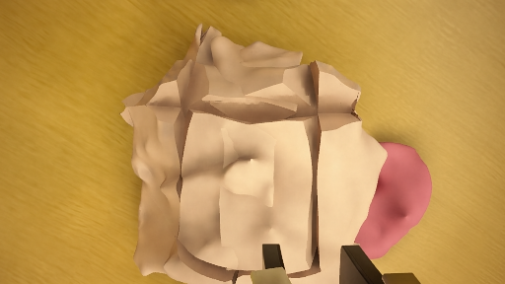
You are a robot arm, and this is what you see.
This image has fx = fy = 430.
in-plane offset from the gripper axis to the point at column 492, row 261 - 20.1 centimetres to the right, 9.8 centimetres down.
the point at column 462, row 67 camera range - 35.2 centimetres.
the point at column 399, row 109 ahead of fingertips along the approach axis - 19.8 centimetres.
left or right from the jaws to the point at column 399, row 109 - Right.
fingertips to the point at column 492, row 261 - 30.3 centimetres.
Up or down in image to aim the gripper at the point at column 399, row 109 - Up.
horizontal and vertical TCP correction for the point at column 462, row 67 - 15.4 centimetres to the right, 7.6 centimetres up.
